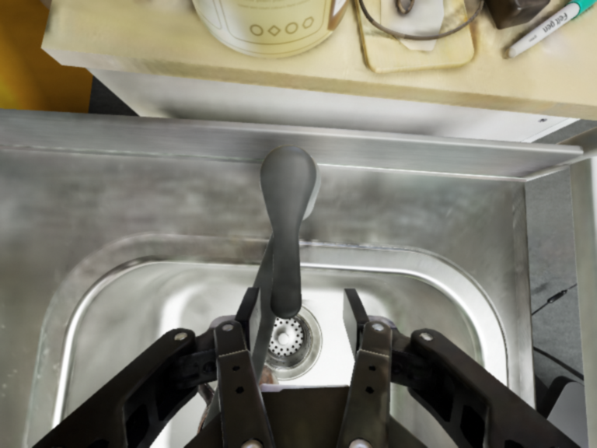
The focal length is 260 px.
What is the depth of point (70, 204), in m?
0.272
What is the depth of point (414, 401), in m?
0.369
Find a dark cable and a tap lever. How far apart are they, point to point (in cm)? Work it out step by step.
Dark cable: at (476, 13), depth ~ 27.8 cm
Tap lever: at (281, 201), depth ~ 16.7 cm
Offset in the image plane ~ 29.0 cm
Depth offset = 27.8 - 16.7 = 11.1 cm
Straight-line distance = sqrt(offset in the image plane**2 + depth offset**2) = sqrt(29.0**2 + 11.1**2) = 31.1 cm
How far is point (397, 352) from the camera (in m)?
0.107
